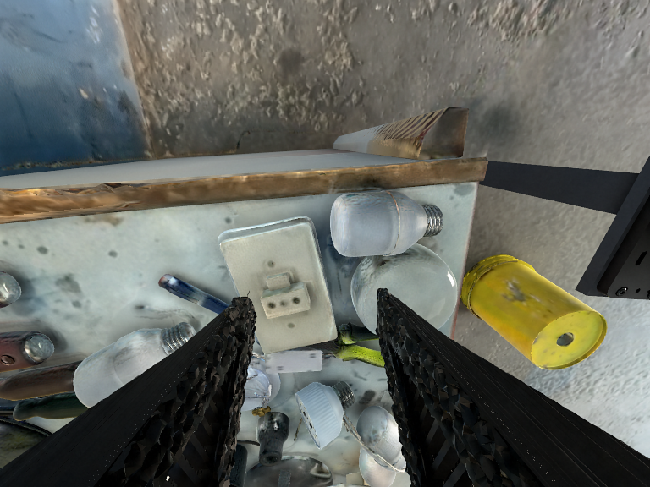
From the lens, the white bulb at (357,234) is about 16.4 cm away.
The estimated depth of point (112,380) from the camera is 19.3 cm.
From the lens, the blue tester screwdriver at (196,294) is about 21.4 cm away.
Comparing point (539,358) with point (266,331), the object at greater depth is point (539,358).
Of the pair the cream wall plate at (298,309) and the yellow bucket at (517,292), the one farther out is the yellow bucket.
